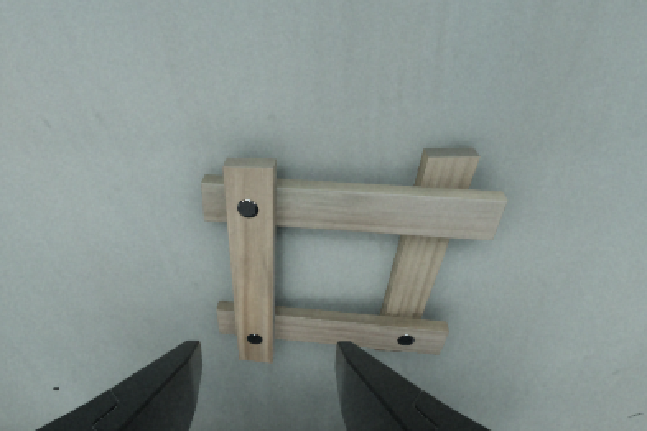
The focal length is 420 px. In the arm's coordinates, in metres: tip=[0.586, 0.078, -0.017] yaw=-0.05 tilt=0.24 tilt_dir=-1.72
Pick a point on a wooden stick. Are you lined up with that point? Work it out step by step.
Wooden stick: at (428, 342)
Where the gripper would land: (272, 245)
Error right in the picture: about 0.074 m
Error up in the picture: about -0.057 m
Picture right, in the arm's axes = (cos(yaw), sin(yaw)) = (cos(-0.05), sin(-0.05)) = (0.999, -0.050)
Picture up, in the arm's axes = (-sin(yaw), cos(yaw)) = (0.050, 0.999)
Move = error right * picture right + error up * picture up = 0.074 * (0.999, -0.050) + (-0.057) * (0.050, 0.999) = (0.071, -0.061) m
New position = tip + move = (0.586, 0.078) + (0.071, -0.061) = (0.657, 0.017) m
Length of the move = sqrt(0.071^2 + (-0.061)^2) = 0.094 m
Lined up (within 0.02 m)? 0.094 >= 0.02, so no
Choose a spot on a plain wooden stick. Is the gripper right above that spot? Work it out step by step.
Plain wooden stick: at (409, 213)
Where the gripper would land: (272, 245)
Error right in the picture: about 0.050 m
Error up in the picture: about 0.015 m
Picture right, in the arm's axes = (cos(yaw), sin(yaw)) = (cos(-0.05), sin(-0.05)) = (0.999, -0.050)
Picture up, in the arm's axes = (-sin(yaw), cos(yaw)) = (0.050, 0.999)
Move = error right * picture right + error up * picture up = 0.050 * (0.999, -0.050) + 0.015 * (0.050, 0.999) = (0.051, 0.012) m
New position = tip + move = (0.586, 0.078) + (0.051, 0.012) = (0.637, 0.090) m
Length of the move = sqrt(0.051^2 + 0.012^2) = 0.052 m
Lined up (within 0.02 m)? 0.052 >= 0.02, so no
